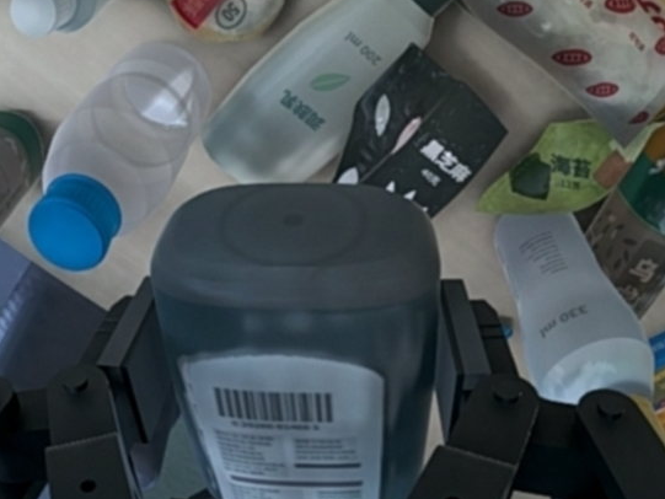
In camera coordinates, the spot at [625, 35] has a depth of 26 centimetres.
The clear bottle seen at [165, 92] has a depth from the camera of 27 centimetres.
In this image, the depth of the spot at [251, 397] is roughly 13 centimetres.
The camera sees the spot at [661, 92] at a depth of 30 centimetres.
Behind the spot at [5, 401], at a greater camera distance, sits the spot at [588, 68], by 18 centimetres.
